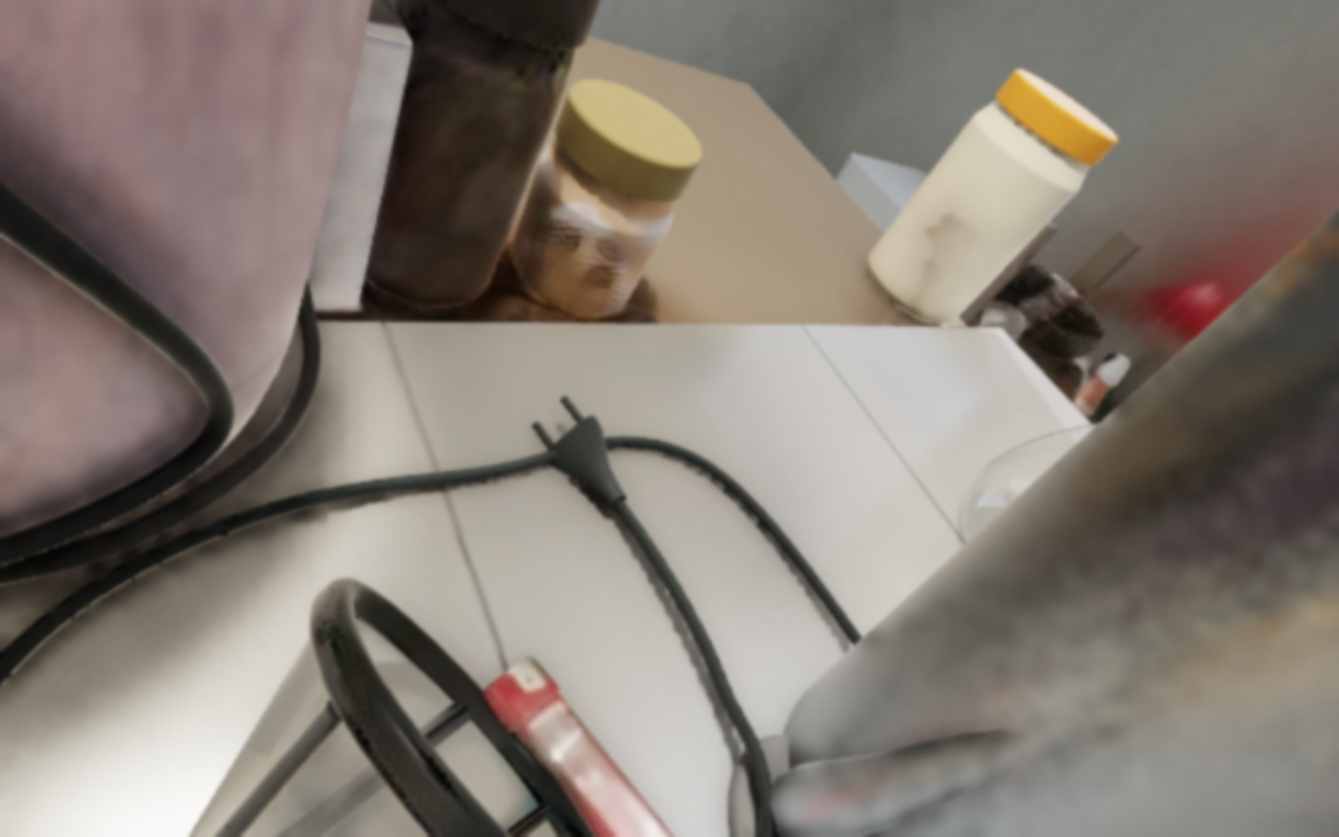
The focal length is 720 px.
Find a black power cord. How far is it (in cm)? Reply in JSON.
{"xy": [595, 473], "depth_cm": 33.2}
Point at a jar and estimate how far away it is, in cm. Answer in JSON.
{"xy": [1013, 178], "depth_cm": 57.5}
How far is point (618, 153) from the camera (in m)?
0.365
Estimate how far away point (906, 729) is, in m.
0.214
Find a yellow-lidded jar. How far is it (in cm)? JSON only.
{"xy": [580, 220], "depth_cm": 39.0}
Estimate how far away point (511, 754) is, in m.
0.242
